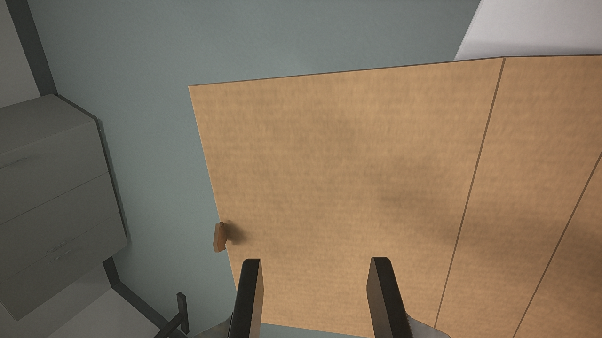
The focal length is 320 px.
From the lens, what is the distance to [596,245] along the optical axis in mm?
164

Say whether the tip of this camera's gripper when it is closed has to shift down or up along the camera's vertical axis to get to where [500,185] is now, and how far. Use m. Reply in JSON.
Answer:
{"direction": "up", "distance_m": 0.031}

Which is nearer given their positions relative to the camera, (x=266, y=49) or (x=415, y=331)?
(x=415, y=331)

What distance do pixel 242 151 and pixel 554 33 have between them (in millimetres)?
151

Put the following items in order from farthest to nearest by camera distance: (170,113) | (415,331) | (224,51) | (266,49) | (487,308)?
(170,113)
(224,51)
(266,49)
(487,308)
(415,331)

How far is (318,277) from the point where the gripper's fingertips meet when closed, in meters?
0.10

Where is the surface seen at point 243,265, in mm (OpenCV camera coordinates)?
(-20, 34, 115)

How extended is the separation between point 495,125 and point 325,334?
74.91 inches

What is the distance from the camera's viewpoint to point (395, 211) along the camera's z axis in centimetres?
17.9

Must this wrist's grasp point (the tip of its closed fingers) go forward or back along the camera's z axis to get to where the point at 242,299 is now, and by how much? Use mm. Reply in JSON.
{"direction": "back", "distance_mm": 23}

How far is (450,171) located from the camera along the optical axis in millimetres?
161

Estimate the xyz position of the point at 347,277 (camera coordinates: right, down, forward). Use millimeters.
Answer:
(30, 71, 211)

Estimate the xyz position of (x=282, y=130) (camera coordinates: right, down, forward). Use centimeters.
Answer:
(-0.9, -1.9, 16.2)

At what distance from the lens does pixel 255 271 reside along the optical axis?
112mm

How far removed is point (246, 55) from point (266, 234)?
108.9 cm

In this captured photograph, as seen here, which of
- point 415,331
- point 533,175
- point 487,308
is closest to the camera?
point 415,331

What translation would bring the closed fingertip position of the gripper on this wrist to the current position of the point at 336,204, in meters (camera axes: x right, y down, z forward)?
(0.014, -0.020, 0.056)

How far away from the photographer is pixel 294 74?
110.6 cm

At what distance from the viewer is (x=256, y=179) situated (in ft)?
0.59

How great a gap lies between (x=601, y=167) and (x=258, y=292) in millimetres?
162

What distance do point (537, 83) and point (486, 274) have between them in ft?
0.38

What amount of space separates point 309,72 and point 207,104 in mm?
959

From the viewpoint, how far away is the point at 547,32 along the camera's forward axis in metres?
0.14

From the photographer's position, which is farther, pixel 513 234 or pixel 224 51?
pixel 224 51

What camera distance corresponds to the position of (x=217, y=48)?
1233mm

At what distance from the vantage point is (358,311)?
0.744ft

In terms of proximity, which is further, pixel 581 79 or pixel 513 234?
pixel 513 234
